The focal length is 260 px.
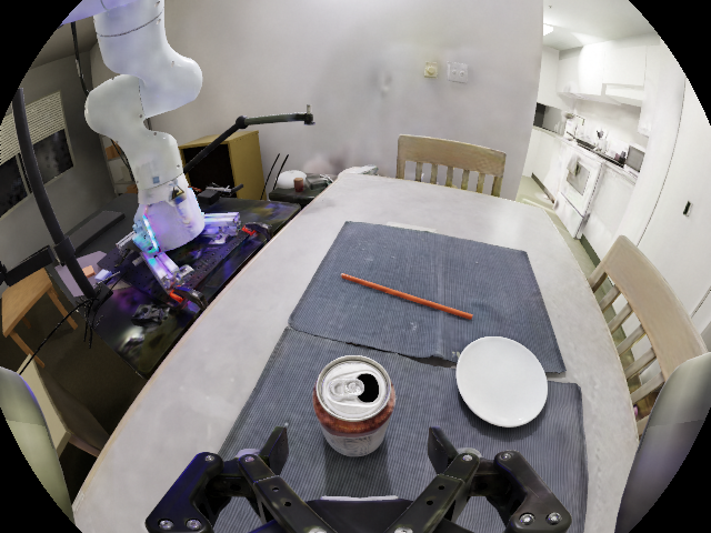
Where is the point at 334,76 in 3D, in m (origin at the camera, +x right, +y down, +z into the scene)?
(-0.132, -1.228, 1.386)

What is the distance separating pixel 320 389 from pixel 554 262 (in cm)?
60.5

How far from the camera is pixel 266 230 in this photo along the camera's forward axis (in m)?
0.571

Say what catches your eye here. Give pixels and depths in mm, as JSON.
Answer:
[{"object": "white plate", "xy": [517, 375], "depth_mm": 290}, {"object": "orange-red straw", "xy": [403, 294], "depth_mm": 414}, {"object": "dark blue-grey cloth", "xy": [371, 315], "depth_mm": 388}, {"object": "chair", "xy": [481, 158], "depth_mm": 835}]

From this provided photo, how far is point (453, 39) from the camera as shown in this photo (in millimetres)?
1032

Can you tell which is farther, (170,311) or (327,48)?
(327,48)

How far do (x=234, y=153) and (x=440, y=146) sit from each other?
143.6 centimetres

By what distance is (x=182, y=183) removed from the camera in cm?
44.9

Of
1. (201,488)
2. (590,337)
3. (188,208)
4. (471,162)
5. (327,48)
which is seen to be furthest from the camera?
(327,48)

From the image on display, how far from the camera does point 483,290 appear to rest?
431 millimetres

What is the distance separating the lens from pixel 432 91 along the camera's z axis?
127.9 centimetres

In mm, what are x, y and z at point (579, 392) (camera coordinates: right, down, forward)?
(321, 181, 249)

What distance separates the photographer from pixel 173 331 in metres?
0.375

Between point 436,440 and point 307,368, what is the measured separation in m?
0.230

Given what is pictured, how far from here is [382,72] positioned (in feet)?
4.250

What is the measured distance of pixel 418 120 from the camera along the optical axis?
1.420m

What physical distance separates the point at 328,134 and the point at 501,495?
74.83 inches

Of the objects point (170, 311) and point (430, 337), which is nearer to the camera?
point (430, 337)
